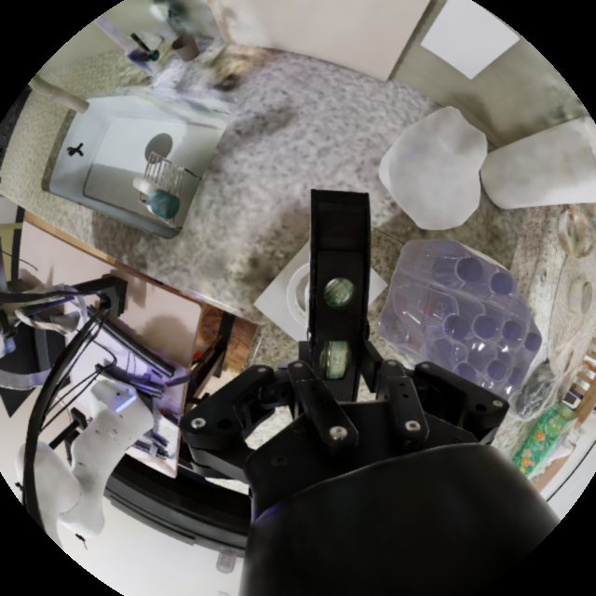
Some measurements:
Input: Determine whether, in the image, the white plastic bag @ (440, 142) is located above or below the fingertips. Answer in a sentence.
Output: The white plastic bag @ (440, 142) appears above the fingertips in the image.
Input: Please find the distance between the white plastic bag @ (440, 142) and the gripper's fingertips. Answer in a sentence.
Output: The white plastic bag @ (440, 142) lies roughly 222 millimetres from the fingertips.
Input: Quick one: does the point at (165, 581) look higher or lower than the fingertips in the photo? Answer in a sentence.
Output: The point at (165, 581) is lower in the photo.
